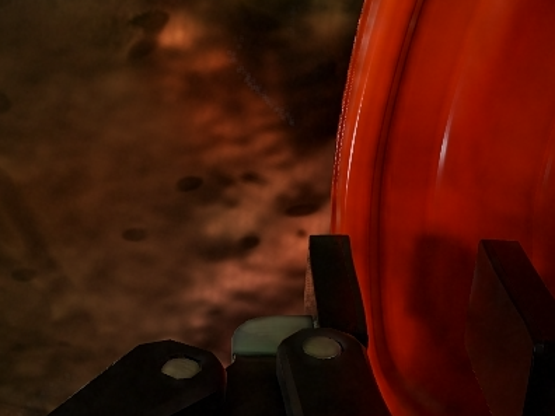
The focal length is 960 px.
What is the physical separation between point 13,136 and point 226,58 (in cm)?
7.3

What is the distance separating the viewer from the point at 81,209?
312 millimetres

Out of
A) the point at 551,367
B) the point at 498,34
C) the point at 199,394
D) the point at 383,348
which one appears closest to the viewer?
the point at 199,394

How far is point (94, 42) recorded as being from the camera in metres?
0.29

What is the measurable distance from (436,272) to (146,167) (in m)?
0.12

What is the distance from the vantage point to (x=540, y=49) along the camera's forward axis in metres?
0.19

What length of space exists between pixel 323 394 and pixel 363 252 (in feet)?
0.30

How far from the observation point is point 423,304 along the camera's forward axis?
8.61 inches

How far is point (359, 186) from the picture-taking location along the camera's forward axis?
0.20 m

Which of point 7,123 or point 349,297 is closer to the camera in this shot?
point 349,297

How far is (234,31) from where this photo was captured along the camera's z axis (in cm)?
29.1

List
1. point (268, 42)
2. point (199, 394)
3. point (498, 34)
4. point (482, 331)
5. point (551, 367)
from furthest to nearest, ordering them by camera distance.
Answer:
point (268, 42), point (498, 34), point (482, 331), point (551, 367), point (199, 394)

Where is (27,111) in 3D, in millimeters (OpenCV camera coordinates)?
(-79, -31, 301)

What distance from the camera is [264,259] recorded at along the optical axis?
12.42 inches

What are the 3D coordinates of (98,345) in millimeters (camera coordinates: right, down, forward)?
(-62, 48, 328)

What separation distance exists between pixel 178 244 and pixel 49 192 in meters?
0.04

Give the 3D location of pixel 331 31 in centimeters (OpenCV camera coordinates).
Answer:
(1.6, -5.2, 29.0)

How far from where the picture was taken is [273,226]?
1.021 ft

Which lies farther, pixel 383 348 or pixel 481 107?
pixel 383 348

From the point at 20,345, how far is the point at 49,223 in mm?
48

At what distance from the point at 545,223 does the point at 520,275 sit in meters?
0.06

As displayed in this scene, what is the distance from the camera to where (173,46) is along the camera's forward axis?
0.961 ft
